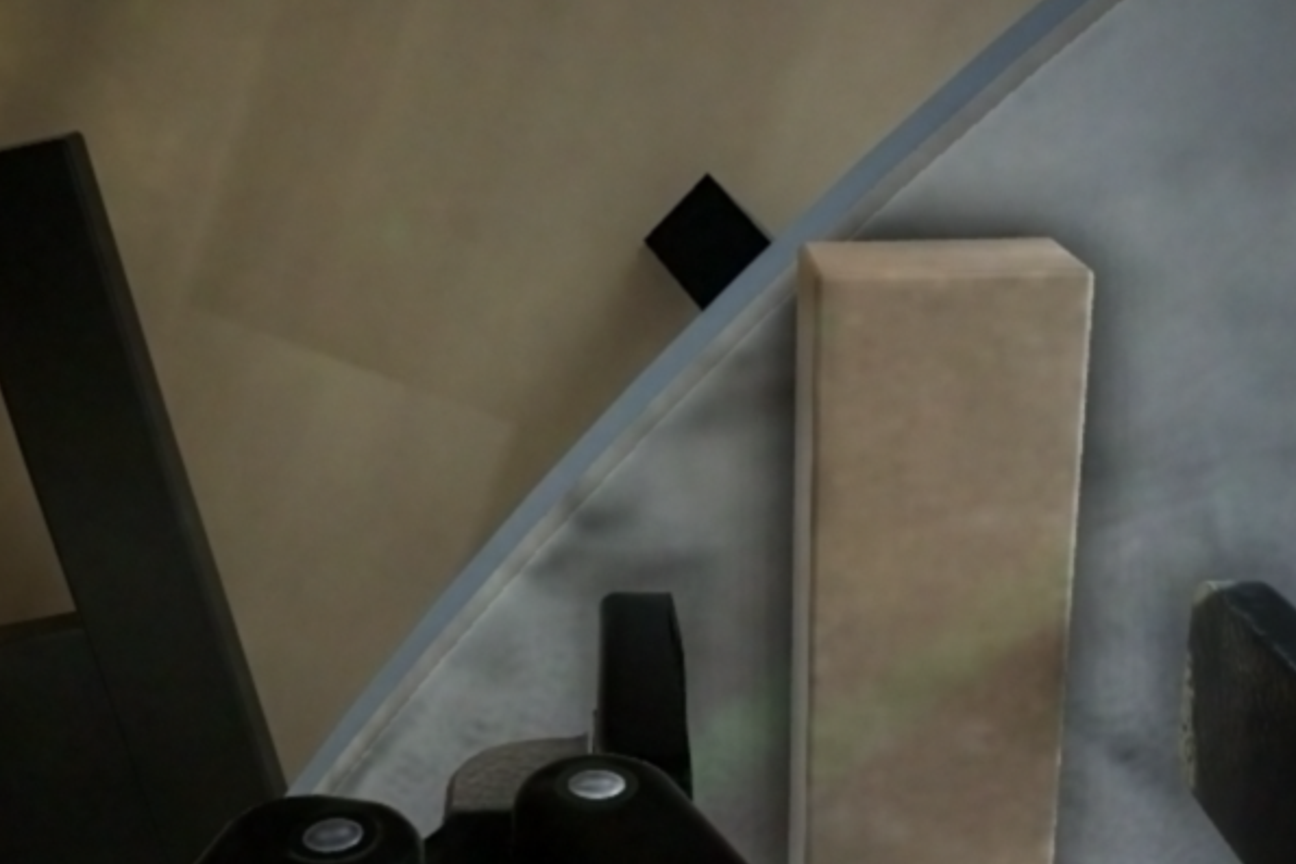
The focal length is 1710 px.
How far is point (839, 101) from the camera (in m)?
0.90
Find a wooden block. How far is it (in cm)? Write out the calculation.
Location: (937, 566)
Opposite edges: (793, 577), (1071, 581)
Apparent span = sqrt((1071 - 793)^2 + (581 - 577)^2) = 278 px
Physical span ≈ 2.6 cm
Distance = focal length * physical span / apparent span = 1710 * 2.6 / 278 = 16.0 cm
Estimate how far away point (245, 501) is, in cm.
96.8
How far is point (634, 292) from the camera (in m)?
0.93
